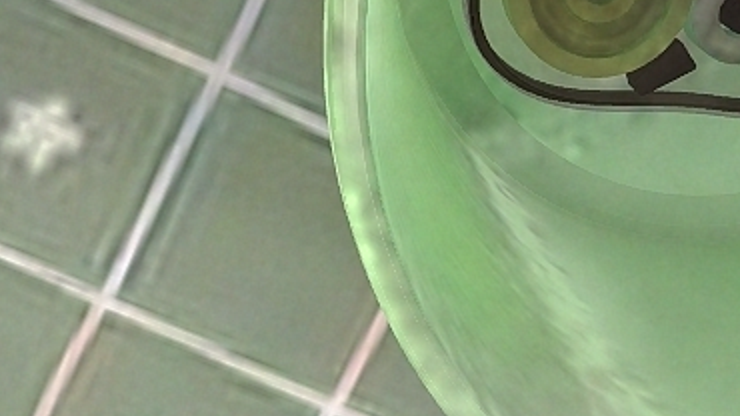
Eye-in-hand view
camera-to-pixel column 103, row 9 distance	28.2 centimeters
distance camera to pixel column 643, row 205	29.7 centimeters
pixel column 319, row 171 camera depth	29.3 centimeters
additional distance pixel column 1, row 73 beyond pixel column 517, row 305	4.9 centimeters
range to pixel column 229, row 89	28.8 centimeters
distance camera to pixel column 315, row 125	29.1 centimeters
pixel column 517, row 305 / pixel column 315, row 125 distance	7.1 centimeters
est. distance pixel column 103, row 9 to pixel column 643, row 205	10.7 centimeters
